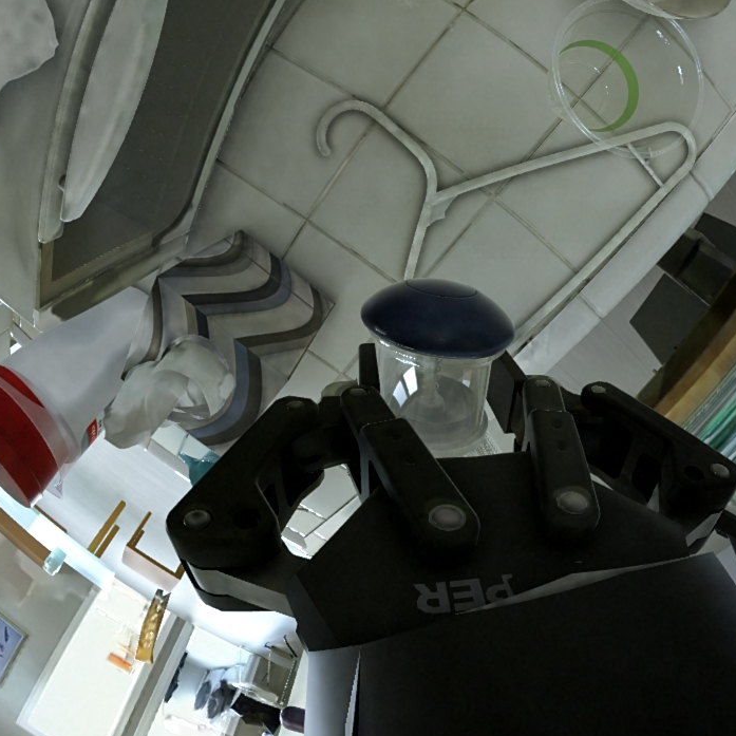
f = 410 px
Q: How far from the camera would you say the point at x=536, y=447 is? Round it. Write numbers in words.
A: Nine centimetres
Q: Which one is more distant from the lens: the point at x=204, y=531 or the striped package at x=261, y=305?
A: The striped package at x=261, y=305
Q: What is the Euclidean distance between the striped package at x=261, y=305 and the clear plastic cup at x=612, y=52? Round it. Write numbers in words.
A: Thirty-two centimetres
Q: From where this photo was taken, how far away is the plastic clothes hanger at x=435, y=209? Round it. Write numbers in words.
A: Thirty-one centimetres
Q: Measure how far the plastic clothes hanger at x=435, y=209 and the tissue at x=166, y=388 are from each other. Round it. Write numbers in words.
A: Twenty-four centimetres
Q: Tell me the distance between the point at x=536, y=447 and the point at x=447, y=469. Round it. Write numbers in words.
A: Two centimetres
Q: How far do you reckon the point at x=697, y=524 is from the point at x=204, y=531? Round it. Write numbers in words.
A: Eleven centimetres
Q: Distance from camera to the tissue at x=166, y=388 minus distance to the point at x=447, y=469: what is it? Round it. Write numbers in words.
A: Seventeen centimetres
